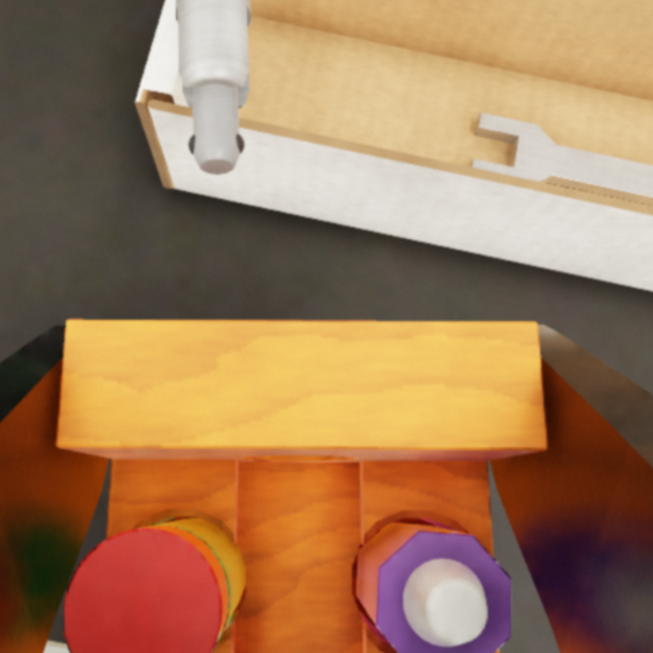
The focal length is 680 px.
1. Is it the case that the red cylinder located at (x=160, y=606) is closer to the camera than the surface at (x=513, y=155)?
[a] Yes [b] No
a
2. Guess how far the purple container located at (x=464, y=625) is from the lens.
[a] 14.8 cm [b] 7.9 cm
b
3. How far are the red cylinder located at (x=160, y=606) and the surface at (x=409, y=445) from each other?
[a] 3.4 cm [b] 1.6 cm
a
